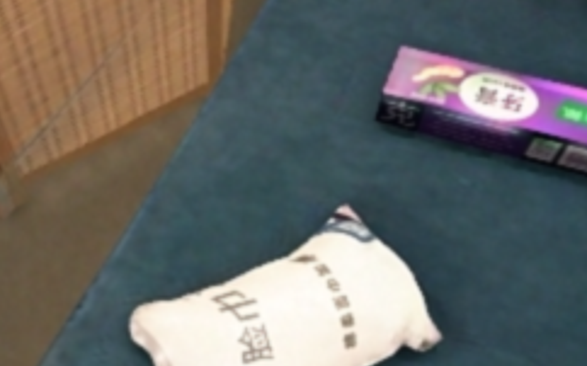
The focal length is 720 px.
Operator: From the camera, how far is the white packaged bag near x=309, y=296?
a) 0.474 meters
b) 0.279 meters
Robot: a
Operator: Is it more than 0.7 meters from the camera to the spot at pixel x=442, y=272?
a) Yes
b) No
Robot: b
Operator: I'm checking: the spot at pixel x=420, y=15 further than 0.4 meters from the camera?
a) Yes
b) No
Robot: a
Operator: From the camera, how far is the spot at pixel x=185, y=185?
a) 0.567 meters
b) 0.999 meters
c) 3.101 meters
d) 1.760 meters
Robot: a
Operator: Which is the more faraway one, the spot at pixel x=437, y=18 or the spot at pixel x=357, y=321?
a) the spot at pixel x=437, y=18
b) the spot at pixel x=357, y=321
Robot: a
